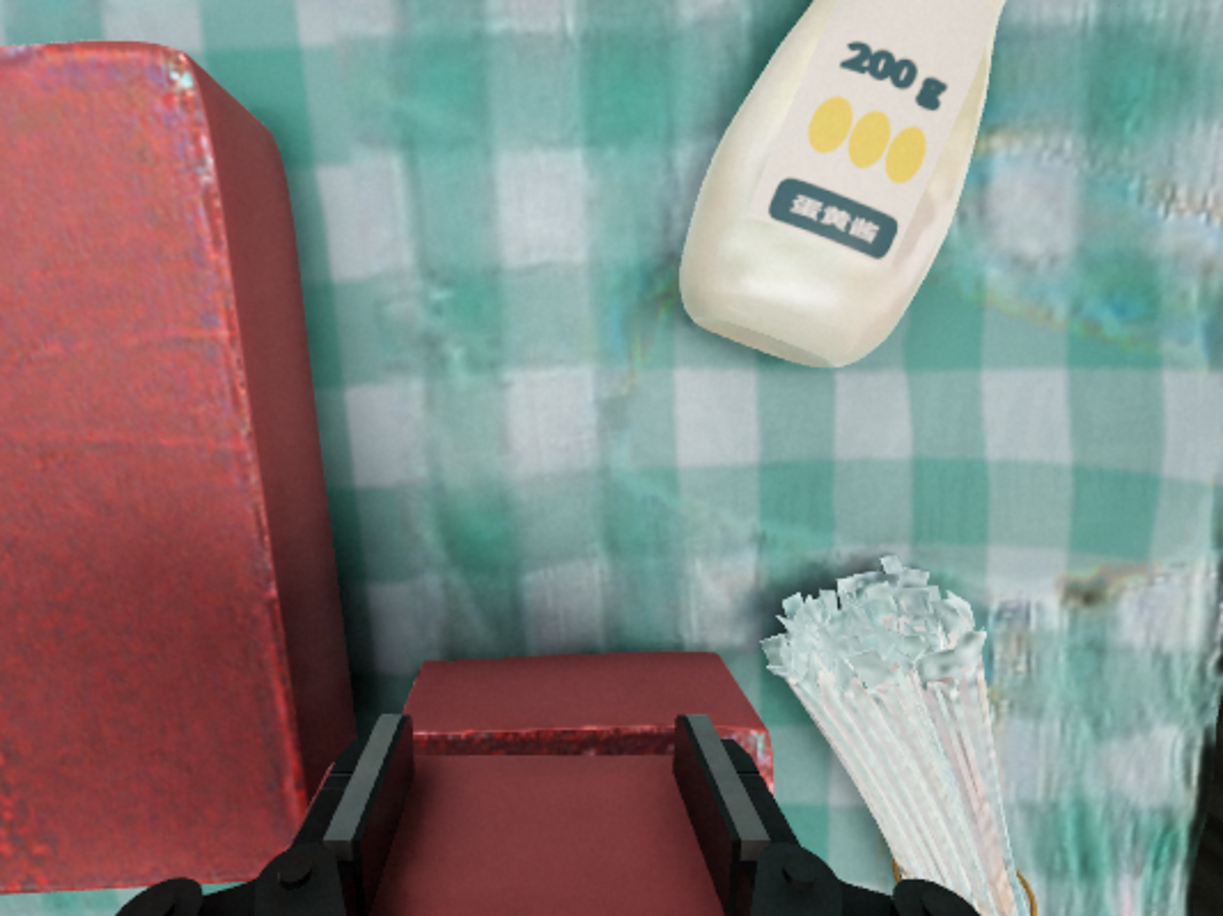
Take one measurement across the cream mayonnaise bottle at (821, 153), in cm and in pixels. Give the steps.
Real span ≈ 6.4 cm
Endpoints: (731, 124), (958, 199)
Apparent span = √((958 - 731)² + (199 - 124)²) = 239 px
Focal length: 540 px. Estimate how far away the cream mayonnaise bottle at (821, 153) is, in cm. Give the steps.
Distance from the camera = focal length · real span / apparent span = 540 · 6.4 / 239 = 14.5 cm
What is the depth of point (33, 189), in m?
0.134
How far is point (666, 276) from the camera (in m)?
0.183
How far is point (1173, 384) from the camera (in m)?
0.190
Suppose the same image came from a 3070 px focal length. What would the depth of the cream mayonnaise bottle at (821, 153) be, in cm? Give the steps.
Distance from the camera = focal length · real span / apparent span = 3070 · 6.4 / 239 = 82.2 cm
